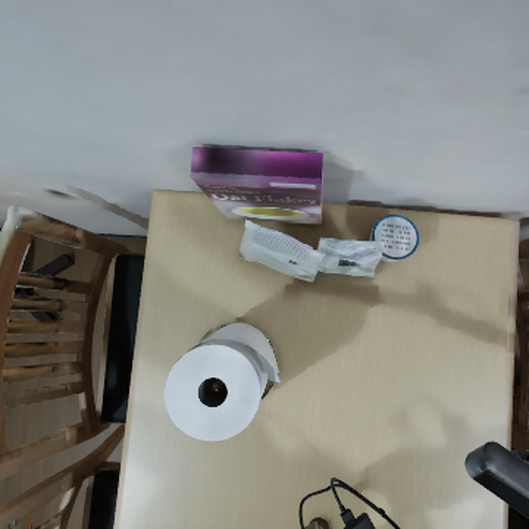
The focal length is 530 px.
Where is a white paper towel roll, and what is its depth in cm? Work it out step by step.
Position in the image: (235, 376)
Edge pixels: (190, 349), (255, 414)
Apparent size = sqrt((255 - 190)^2 + (414 - 349)^2) = 92 px
Physical size: about 13.2 cm
Distance = focal length * physical size / apparent size = 530 * 13.2 / 92 = 76.0 cm
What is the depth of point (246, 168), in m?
0.77
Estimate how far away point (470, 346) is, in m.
1.08
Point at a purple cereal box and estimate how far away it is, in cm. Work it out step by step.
Position in the image: (252, 175)
Edge pixels: (194, 182), (321, 188)
Apparent size = sqrt((321 - 194)^2 + (188 - 182)^2) = 127 px
Physical size: about 19.0 cm
Distance = focal length * physical size / apparent size = 530 * 19.0 / 127 = 79.3 cm
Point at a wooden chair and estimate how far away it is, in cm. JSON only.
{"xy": [128, 278], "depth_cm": 134.9}
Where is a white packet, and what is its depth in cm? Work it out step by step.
Position in the image: (359, 256)
Edge pixels: (241, 245), (375, 266)
Apparent size = sqrt((375 - 241)^2 + (266 - 245)^2) = 136 px
Physical size: about 25.6 cm
Distance = focal length * physical size / apparent size = 530 * 25.6 / 136 = 99.8 cm
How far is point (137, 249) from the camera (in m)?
1.82
